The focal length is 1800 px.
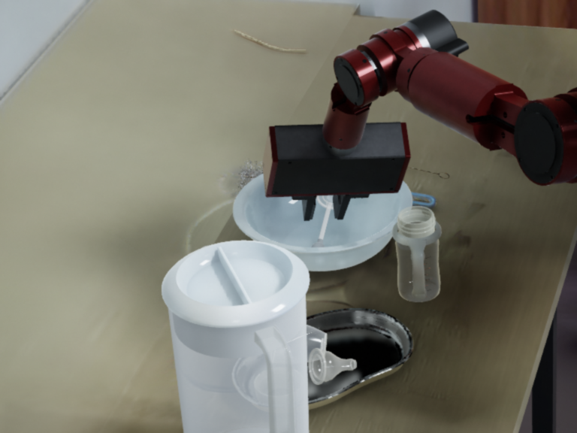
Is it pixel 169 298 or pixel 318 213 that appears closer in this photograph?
pixel 169 298

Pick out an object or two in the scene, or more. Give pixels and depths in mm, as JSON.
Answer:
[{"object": "clear silicone teat", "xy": [332, 365], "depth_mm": 1836}, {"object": "pitcher lid", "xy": [199, 286], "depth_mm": 1648}, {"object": "baby bottle", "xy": [412, 269], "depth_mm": 1907}]

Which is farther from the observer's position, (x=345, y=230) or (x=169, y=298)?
(x=345, y=230)

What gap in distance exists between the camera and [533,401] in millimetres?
2610

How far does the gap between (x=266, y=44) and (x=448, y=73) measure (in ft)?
2.79

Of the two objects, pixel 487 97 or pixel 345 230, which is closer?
pixel 487 97

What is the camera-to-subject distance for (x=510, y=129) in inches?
65.22

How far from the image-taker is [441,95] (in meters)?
1.70

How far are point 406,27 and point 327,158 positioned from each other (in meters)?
0.18

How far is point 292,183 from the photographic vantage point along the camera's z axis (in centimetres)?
195.8

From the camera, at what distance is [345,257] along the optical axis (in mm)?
1980

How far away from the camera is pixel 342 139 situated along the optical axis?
188.2 cm

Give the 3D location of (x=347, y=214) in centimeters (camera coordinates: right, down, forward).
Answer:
(6.9, -0.2, 210.9)

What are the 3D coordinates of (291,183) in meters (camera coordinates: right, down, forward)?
(0.004, -0.036, 1.957)

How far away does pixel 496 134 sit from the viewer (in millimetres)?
1667

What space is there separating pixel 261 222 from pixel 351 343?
23.7 centimetres

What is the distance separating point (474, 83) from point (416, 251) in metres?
0.28

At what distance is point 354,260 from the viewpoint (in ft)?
6.54
